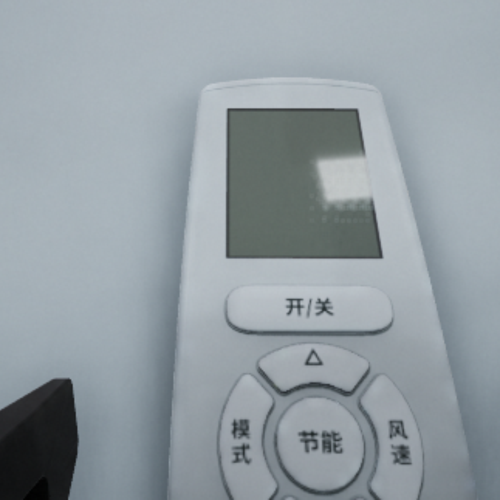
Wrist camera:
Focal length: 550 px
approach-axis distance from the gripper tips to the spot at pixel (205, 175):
2 inches
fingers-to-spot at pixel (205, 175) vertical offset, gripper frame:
1 inch up
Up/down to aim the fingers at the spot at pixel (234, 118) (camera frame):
Up
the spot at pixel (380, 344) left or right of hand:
Right
